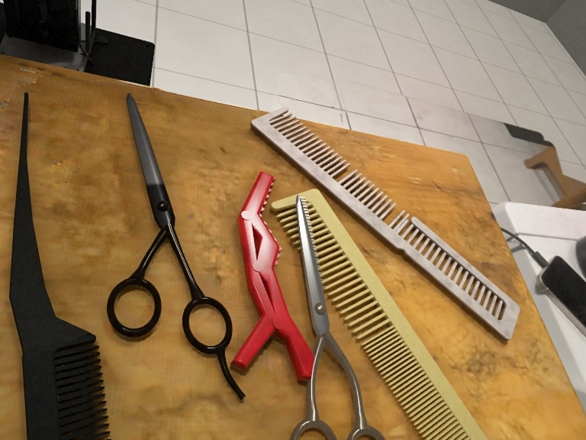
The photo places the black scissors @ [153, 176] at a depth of 22.8 centimeters.
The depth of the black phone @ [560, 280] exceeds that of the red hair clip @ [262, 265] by 32.9 centimeters.
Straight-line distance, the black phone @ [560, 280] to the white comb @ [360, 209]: 41.2 centimeters.
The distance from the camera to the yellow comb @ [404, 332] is 23.2 centimeters.
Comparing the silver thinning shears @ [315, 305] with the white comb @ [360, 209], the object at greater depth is the white comb.
